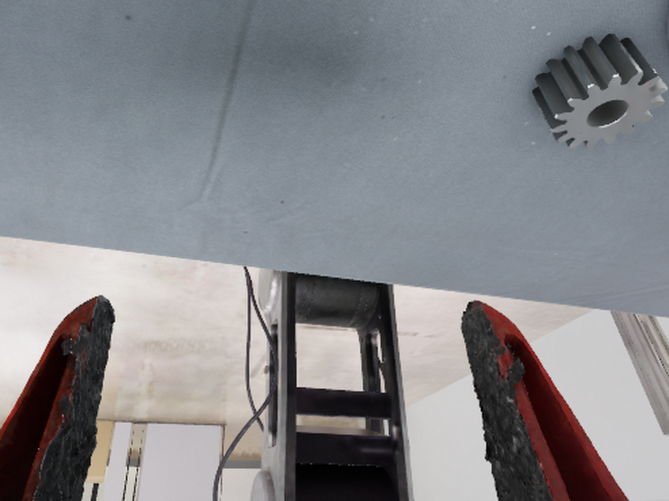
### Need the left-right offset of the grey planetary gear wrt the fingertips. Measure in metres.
right by 0.119 m

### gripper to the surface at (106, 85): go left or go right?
left

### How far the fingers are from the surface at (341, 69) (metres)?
0.126 m

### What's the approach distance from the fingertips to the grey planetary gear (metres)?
0.104 m

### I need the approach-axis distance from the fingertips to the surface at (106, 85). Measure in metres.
0.123 m

